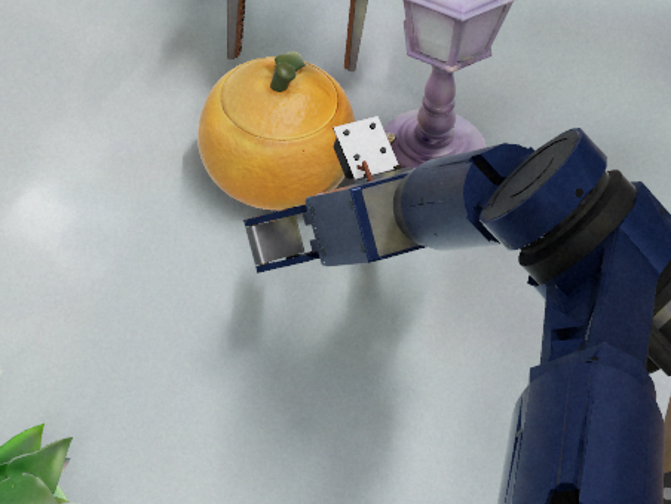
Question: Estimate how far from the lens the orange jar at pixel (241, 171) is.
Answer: about 1.28 m

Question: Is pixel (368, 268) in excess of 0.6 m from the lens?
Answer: yes

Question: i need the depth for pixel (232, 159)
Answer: about 1.28 m

